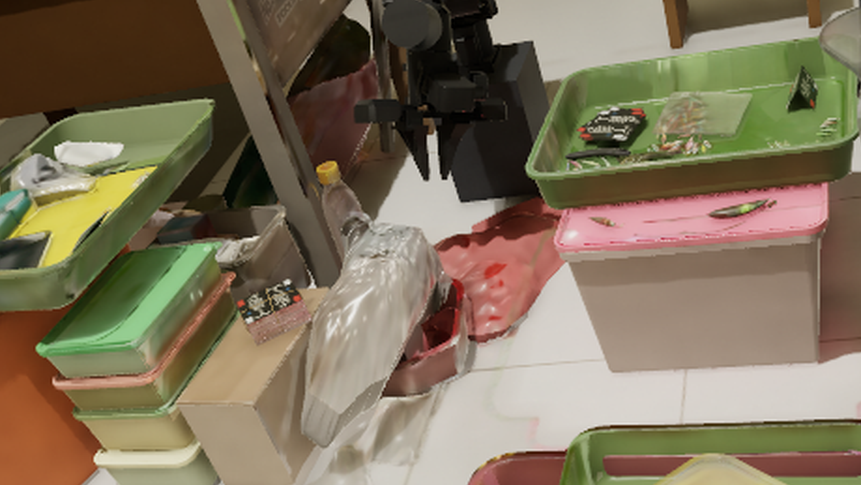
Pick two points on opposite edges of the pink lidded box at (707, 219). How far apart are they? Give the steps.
Actual span ~ 28.8 cm
Endpoints: (555, 235), (828, 207)
Span in the image = sqrt((828 - 555)**2 + (235 - 207)**2) = 274 px
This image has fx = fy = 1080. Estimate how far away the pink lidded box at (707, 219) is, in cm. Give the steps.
Depth = focal length * actual span / span in the image = 1080 * 28.8 / 274 = 113.5 cm
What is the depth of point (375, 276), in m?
1.21
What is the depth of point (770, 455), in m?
0.92
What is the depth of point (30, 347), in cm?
121.6
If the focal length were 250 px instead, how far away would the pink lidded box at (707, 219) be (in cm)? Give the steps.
Depth = focal length * actual span / span in the image = 250 * 28.8 / 274 = 26.3 cm
